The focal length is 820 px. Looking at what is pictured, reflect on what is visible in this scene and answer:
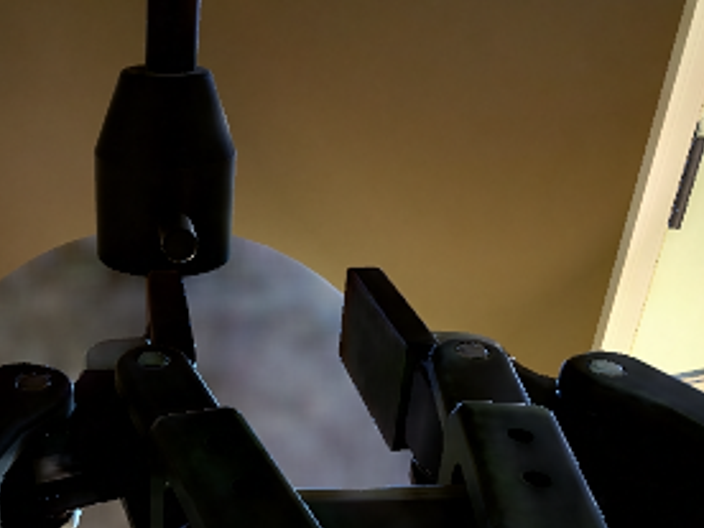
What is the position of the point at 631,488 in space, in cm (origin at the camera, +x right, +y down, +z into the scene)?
(4.2, 3.7, 14.5)

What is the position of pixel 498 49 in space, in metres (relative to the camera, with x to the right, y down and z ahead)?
(0.124, -0.199, 0.867)

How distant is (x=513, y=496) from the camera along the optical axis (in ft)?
0.317

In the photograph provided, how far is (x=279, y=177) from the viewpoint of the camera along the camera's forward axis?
0.786m

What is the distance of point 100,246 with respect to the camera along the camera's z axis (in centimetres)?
26.0

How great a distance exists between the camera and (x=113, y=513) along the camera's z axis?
0.685 ft

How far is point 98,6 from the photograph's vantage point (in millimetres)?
643

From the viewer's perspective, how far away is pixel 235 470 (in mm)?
93

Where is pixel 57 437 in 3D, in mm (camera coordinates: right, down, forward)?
(-43, 25, 111)

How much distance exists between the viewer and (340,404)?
250 millimetres

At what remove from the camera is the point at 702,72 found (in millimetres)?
1008

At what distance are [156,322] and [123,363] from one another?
0.83 inches

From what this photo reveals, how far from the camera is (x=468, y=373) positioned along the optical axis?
5.13 inches
